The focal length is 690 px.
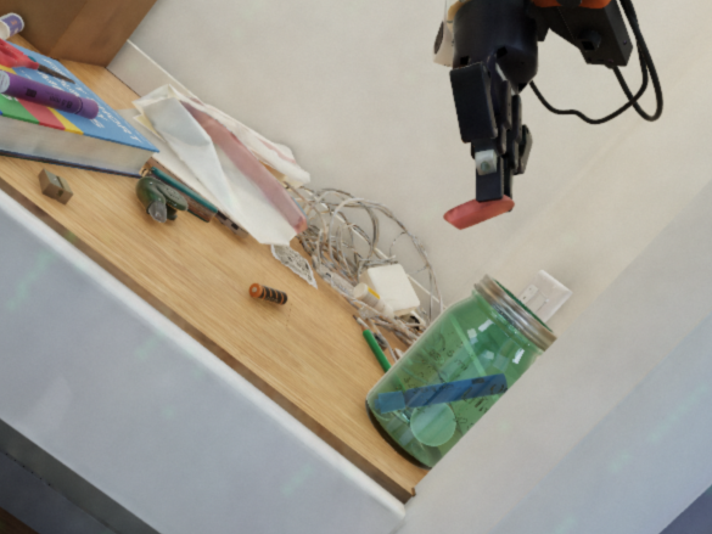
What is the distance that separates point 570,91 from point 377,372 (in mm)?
594

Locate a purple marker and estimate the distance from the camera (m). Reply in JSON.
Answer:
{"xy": [63, 100], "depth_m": 0.574}

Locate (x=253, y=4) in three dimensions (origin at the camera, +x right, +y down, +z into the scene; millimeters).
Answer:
(-156, -401, 1041)

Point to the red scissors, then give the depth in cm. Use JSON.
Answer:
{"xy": [1, 55], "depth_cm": 56.8}

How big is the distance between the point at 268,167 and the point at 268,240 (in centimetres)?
17.9

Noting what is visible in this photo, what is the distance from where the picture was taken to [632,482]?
41.7cm

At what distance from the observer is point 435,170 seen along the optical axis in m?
1.106

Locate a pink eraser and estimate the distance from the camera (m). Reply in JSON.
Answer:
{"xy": [477, 214], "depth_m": 0.562}

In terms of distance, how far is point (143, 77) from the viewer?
3.431ft

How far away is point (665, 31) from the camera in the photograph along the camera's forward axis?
1.062m

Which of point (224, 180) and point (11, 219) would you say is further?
point (224, 180)

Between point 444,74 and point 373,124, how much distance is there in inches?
5.34

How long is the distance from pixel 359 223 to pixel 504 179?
0.564 meters

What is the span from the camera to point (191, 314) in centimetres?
53.1

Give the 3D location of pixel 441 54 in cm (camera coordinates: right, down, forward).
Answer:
(8.4, -20.9, 67.2)

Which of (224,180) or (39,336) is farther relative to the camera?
(224,180)

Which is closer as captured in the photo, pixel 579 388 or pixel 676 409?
pixel 676 409

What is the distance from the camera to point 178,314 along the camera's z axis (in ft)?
1.686

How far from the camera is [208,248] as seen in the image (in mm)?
692

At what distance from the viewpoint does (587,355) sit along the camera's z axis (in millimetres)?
485
